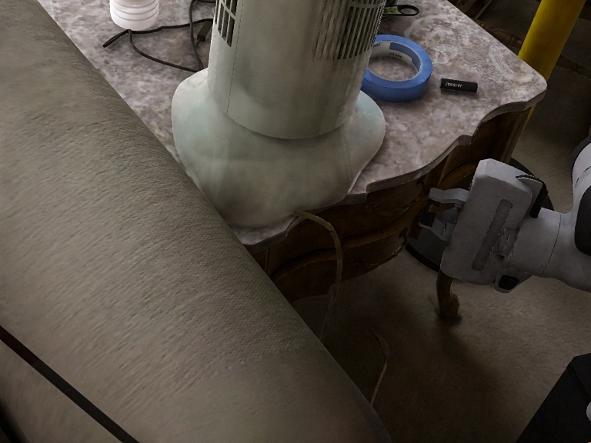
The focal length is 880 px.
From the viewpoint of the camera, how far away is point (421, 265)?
1694mm

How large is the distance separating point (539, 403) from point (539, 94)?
59.5 cm

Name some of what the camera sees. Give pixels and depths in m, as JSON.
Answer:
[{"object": "power cord", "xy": [208, 28], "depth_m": 1.194}, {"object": "battery", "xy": [451, 85], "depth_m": 1.173}, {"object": "blue tape roll", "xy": [425, 64], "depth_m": 1.172}]

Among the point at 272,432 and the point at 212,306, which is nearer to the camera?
the point at 272,432

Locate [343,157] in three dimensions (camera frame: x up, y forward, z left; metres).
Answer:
(0.074, 1.014, -0.055)

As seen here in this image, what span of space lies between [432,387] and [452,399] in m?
0.04

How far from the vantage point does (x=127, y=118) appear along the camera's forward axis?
93.6cm

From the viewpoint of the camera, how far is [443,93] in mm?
1178

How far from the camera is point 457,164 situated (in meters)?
1.27

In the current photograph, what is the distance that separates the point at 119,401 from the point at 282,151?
1.160 feet

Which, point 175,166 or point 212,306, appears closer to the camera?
point 212,306

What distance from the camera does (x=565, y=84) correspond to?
6.841ft

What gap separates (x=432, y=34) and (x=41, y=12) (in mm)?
542

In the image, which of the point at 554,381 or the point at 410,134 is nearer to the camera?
the point at 410,134

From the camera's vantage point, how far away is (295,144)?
0.97 meters

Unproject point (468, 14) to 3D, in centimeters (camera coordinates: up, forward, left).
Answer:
(50.3, 214.4, -41.9)

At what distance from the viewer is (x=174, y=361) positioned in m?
0.74

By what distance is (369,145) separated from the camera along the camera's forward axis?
1066 mm
